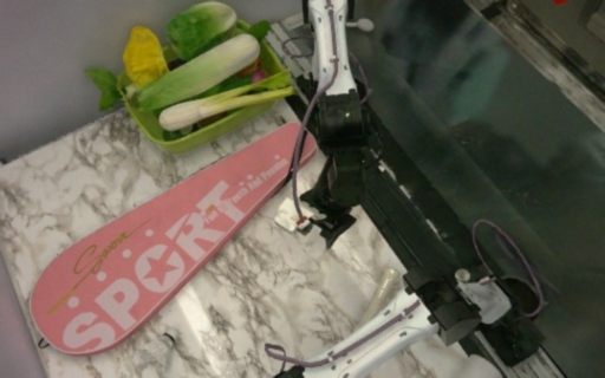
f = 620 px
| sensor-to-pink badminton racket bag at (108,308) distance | 1.22 m. |
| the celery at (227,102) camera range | 1.35 m. |
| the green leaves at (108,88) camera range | 1.41 m. |
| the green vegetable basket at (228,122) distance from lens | 1.40 m. |
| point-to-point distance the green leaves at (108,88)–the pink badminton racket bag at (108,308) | 0.51 m. |
